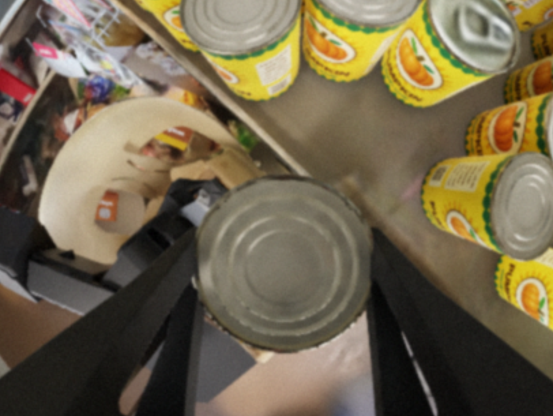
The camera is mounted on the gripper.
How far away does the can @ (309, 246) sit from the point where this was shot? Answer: The distance from the camera to the can @ (309, 246) is 8.8 cm.
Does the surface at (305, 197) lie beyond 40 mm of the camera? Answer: Yes
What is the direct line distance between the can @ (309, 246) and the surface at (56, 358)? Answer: The real-world distance between the can @ (309, 246) and the surface at (56, 358) is approximately 6.9 cm.
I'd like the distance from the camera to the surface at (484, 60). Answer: The camera is separated from the surface at (484, 60) by 10.9 cm.
